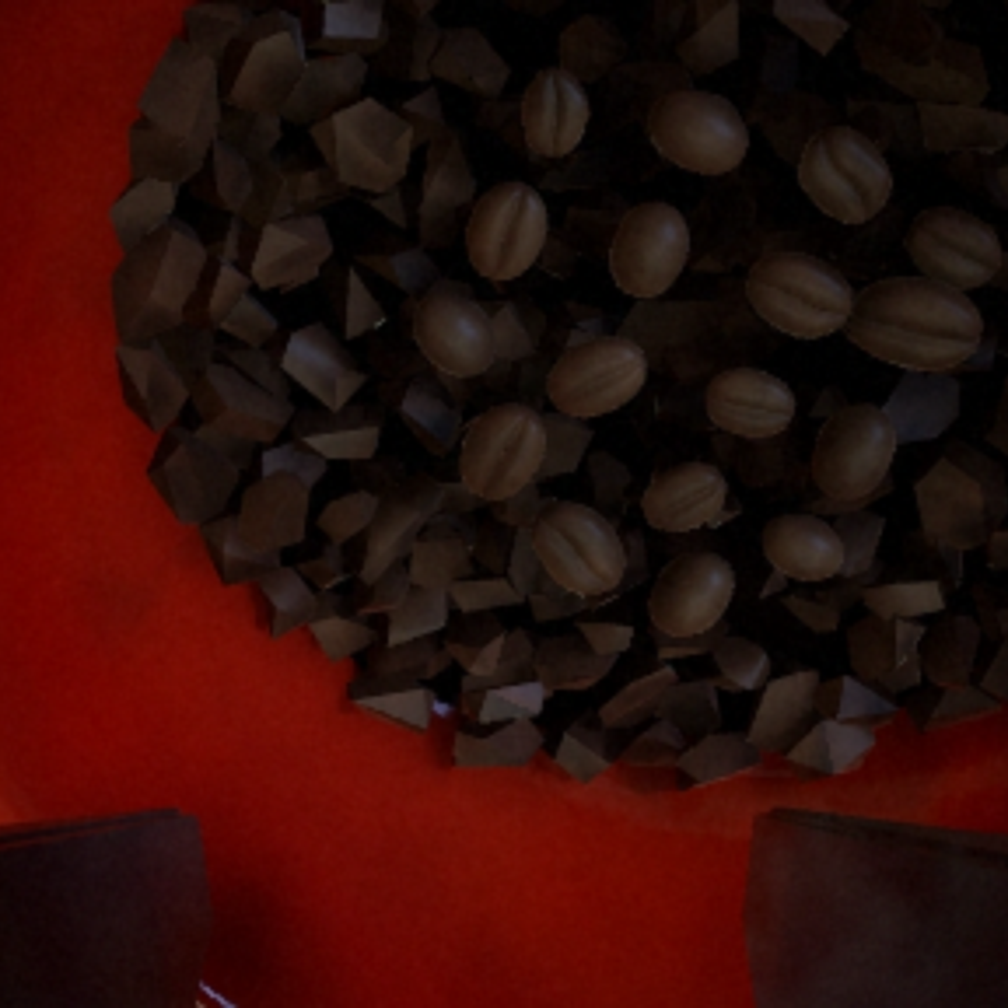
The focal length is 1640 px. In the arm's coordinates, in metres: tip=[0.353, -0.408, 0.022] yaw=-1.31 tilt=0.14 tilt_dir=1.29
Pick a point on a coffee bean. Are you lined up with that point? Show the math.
Coffee bean: pixel (859, 470)
Where the gripper would land: (544, 540)
Gap right in the picture ≈ 0.030 m
Gap up in the picture ≈ 0.010 m
Picture right, in the arm's axes = (cos(yaw), sin(yaw)) = (cos(-1.31), sin(-1.31)) = (0.258, -0.966)
Picture up, in the arm's axes = (-sin(yaw), cos(yaw)) = (0.966, 0.258)
Move = gap right × picture right + gap up × picture up = 0.030 × (0.258, -0.966) + 0.010 × (0.966, 0.258) = (0.017, -0.026) m
New position = tip + move = (0.353, -0.408) + (0.017, -0.026) = (0.370, -0.434) m
Length of the move = √(0.017² + (-0.026)²) = 0.031 m
Lined up (within 0.02 m)? 0.031 ≥ 0.02, so no
